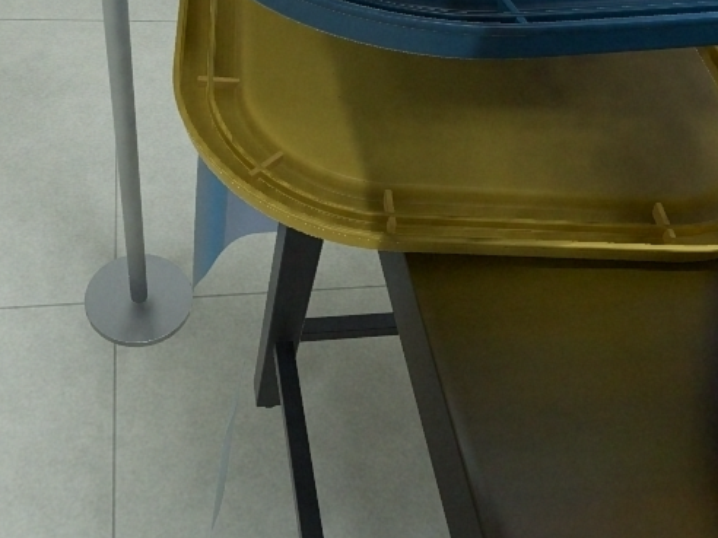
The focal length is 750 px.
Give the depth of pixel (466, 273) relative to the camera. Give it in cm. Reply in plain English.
Its depth is about 17.4 centimeters.
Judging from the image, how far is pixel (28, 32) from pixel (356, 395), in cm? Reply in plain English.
About 85.4 centimeters, straight-line.
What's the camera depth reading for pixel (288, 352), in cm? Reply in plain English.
Around 80.1 centimeters.
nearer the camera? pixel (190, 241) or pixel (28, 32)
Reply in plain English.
That's pixel (190, 241).
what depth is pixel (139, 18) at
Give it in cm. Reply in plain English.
It's roughly 132.6 centimeters from the lens.
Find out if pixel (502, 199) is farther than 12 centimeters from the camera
yep
